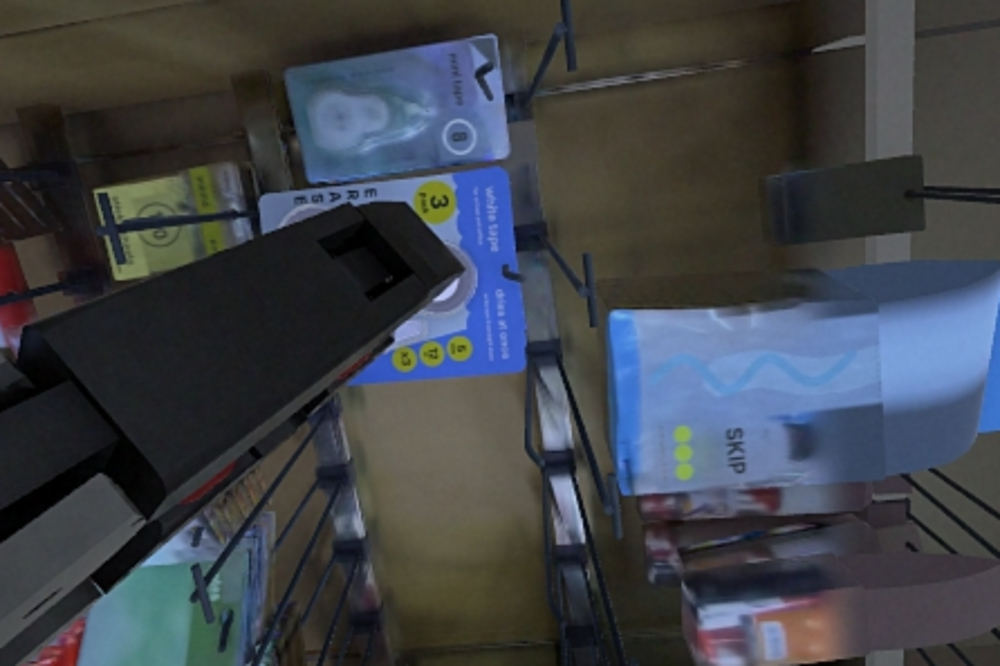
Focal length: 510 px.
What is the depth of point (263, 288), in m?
0.126
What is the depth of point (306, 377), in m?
0.119
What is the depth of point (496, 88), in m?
0.364
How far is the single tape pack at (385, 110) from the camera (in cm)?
37.5
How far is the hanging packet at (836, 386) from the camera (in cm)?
32.2
